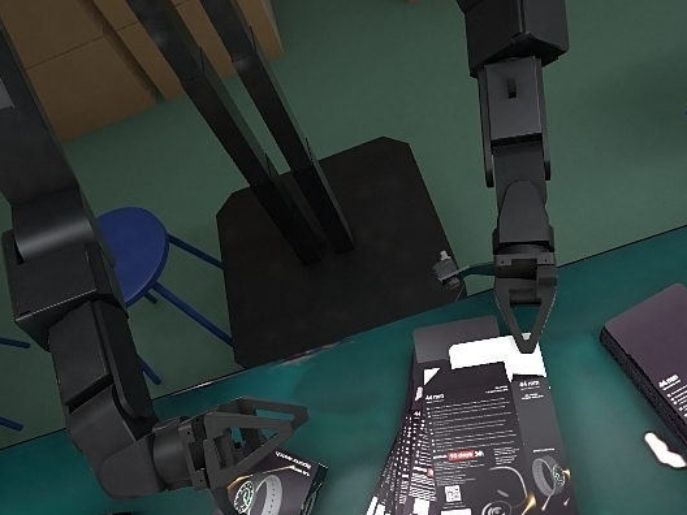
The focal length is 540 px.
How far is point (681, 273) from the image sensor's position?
26.01 inches

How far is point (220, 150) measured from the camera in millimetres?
2118

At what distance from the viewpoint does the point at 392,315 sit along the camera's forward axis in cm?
129.4

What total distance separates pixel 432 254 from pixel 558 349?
2.312 ft

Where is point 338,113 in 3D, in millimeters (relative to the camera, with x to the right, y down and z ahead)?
(-17, -537, 2042)

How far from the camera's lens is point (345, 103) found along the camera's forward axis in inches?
81.11

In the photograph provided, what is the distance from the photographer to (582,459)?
1.927 feet

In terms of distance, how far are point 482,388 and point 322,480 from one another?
0.224 m

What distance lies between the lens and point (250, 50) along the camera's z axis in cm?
88.7

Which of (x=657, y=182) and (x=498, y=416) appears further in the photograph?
(x=657, y=182)

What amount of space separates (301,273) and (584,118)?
1053mm

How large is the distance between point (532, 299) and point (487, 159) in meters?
0.188

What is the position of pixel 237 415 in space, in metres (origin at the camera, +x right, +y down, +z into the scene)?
(-0.100, 0.149, 0.500)

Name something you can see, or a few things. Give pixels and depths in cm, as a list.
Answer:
- stool (134,230): 137.0 cm
- flattened cardboard boxes (518,493): 54.5 cm

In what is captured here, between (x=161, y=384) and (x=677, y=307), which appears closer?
(x=677, y=307)

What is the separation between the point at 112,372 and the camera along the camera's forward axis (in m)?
0.558

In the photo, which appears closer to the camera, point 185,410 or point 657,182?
point 185,410

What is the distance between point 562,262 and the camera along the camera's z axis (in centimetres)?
151.5
